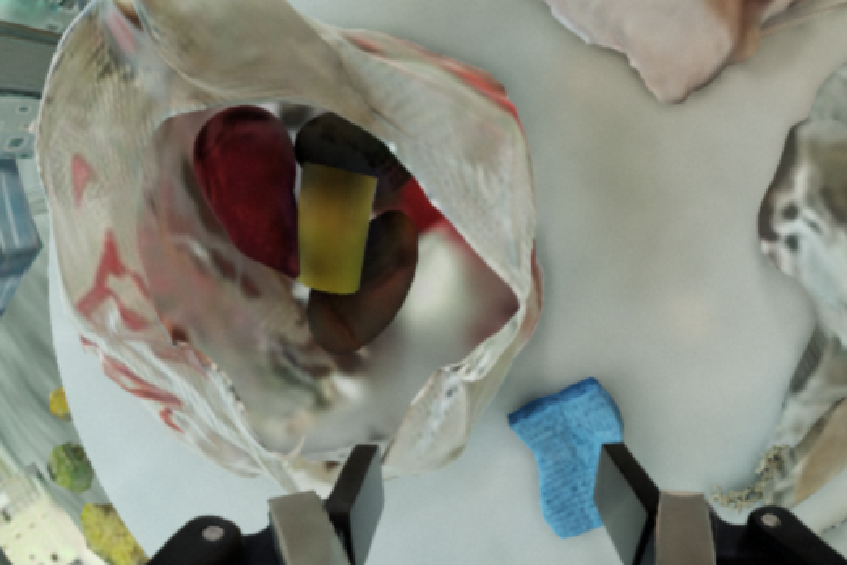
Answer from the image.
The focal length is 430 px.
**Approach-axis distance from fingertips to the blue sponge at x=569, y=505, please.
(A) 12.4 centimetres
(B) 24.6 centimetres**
(A)

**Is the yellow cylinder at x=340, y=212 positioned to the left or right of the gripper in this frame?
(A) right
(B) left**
(B)

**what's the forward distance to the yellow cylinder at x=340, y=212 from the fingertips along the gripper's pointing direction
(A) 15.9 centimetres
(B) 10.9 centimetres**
(B)

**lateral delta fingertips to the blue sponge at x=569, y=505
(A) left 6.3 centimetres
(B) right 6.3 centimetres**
(B)

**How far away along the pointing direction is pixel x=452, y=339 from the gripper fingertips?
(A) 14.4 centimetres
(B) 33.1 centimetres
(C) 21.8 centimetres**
(A)

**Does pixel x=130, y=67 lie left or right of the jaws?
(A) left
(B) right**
(A)

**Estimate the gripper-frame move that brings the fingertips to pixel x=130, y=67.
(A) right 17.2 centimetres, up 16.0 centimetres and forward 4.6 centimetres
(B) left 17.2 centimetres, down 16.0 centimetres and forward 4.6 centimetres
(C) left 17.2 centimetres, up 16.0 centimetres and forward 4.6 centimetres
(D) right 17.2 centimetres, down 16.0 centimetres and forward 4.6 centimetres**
(C)

